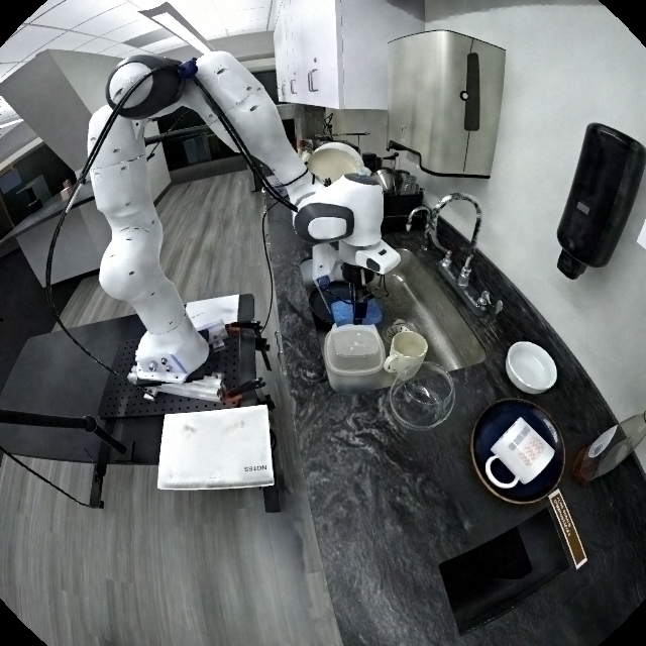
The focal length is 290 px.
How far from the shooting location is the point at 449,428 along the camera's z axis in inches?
19.87

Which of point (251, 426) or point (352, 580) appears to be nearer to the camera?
point (352, 580)

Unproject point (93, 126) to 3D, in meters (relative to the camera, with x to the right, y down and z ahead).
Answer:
(-0.370, -0.316, 0.290)

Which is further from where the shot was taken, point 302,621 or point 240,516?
point 240,516

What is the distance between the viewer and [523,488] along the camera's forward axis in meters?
0.385

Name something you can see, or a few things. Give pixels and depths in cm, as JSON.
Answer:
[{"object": "wall cupboard door", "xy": [332, 45], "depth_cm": 66.7}, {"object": "white mug", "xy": [525, 442], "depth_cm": 37.6}, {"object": "white bowl", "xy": [523, 358], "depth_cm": 58.7}]

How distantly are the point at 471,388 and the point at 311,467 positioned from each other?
1.221 feet

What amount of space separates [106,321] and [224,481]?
0.847 metres

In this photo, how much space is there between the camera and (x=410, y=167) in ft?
3.460

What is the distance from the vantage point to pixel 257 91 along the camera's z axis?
33.7 centimetres

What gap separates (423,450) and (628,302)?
0.485 m

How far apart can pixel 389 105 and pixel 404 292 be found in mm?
642

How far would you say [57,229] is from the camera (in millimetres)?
281

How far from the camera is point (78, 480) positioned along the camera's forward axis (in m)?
1.103

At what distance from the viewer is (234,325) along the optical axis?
2.845 feet

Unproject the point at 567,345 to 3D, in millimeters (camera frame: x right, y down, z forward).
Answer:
(549, 51, 494)

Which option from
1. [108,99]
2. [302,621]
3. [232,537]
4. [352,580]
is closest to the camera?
[108,99]

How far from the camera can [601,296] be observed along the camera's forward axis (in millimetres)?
386
